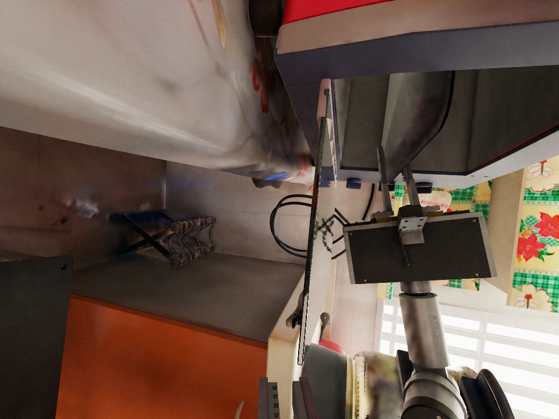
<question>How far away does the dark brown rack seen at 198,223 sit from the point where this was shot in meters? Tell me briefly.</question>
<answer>0.960 metres.</answer>
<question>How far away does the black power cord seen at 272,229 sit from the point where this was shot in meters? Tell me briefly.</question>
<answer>0.866 metres.</answer>
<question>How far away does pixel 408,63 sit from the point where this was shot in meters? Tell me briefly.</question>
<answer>0.196 metres.</answer>
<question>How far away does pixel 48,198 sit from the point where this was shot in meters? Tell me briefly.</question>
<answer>0.674 metres.</answer>
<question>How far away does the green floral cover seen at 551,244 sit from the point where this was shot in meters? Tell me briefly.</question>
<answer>0.748 metres.</answer>
